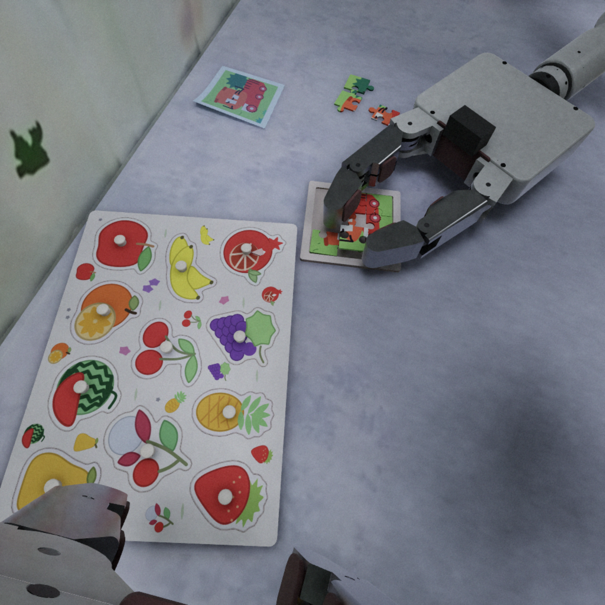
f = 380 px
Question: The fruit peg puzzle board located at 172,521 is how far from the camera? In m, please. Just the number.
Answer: 0.293

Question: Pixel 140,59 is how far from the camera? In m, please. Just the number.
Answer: 0.453

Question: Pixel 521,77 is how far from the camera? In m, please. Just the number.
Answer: 0.429

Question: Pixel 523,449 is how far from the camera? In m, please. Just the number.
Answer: 0.337

